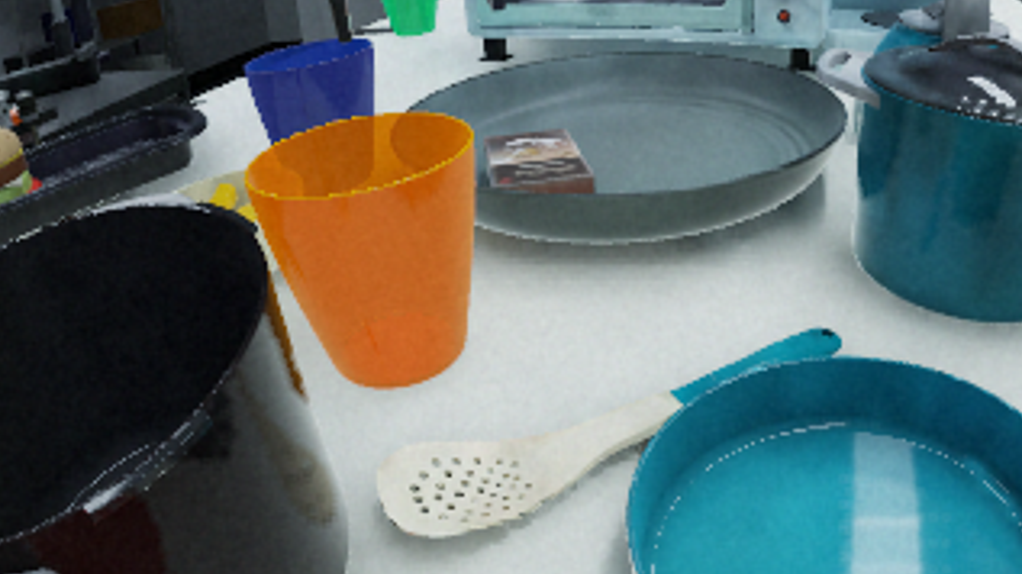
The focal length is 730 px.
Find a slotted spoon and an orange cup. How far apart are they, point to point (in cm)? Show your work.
Slotted spoon: pixel (556, 462), depth ≈ 19.9 cm
Orange cup: pixel (356, 204), depth ≈ 19.6 cm
Gap in the image plane ≈ 9.2 cm
Depth gap = 19.9 - 19.6 = 0.3 cm
Straight-line distance = sqrt(gap in the image plane^2 + depth gap^2) = sqrt(9.2^2 + 0.3^2) = 9.2 cm
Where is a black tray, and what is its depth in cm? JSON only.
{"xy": [159, 156], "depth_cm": 44.7}
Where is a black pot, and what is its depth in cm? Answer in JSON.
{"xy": [130, 353], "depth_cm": 18.5}
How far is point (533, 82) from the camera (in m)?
0.499
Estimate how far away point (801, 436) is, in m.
0.204
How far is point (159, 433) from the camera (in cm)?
19.6
